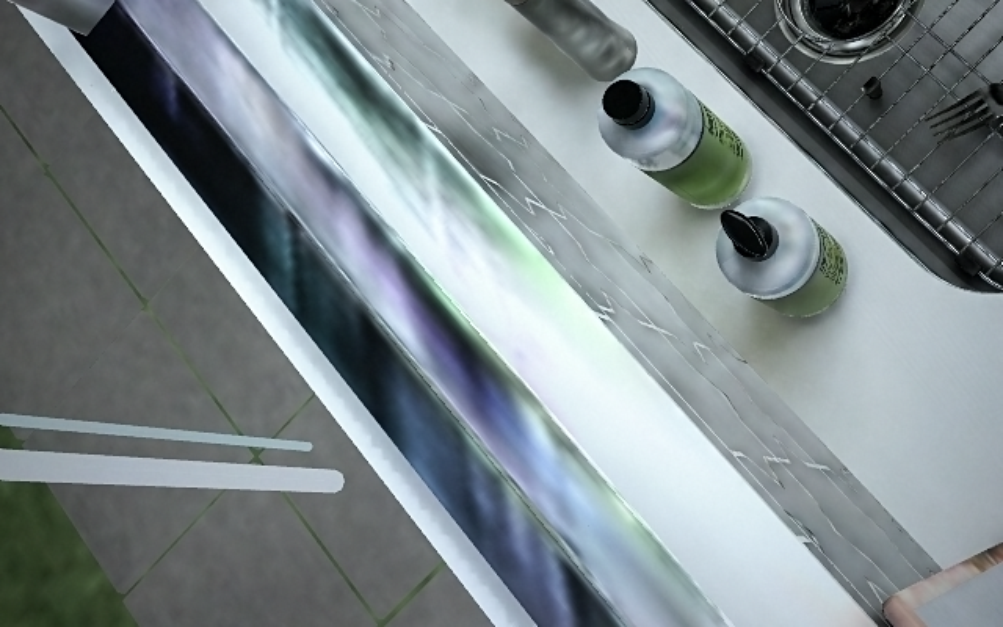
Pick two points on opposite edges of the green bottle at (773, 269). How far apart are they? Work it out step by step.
True size ≈ 6.3 cm
Endpoints: (753, 297), (811, 219)
Size in the image = √((811 − 753)² + (297 − 219)²) = 97 px
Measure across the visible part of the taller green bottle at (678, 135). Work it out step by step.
True size ≈ 6.1 cm
Endpoints: (649, 176), (702, 103)
Size in the image = √((702 − 649)² + (176 − 103)²) = 90 px
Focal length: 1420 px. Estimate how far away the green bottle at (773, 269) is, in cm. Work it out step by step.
Distance from the camera = focal length × true size ÷ size in the image = 1420 × 6.3 ÷ 97 = 92.2 cm
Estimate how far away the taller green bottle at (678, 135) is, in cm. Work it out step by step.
Distance from the camera = focal length × true size ÷ size in the image = 1420 × 6.1 ÷ 90 = 96.2 cm
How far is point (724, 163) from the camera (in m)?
0.997
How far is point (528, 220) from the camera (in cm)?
81.0
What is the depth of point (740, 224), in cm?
87.3
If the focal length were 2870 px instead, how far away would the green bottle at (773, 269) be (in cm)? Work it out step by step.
Distance from the camera = focal length × true size ÷ size in the image = 2870 × 6.3 ÷ 97 = 186.4 cm
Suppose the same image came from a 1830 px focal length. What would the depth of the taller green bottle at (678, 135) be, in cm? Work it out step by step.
Distance from the camera = focal length × true size ÷ size in the image = 1830 × 6.1 ÷ 90 = 124.0 cm
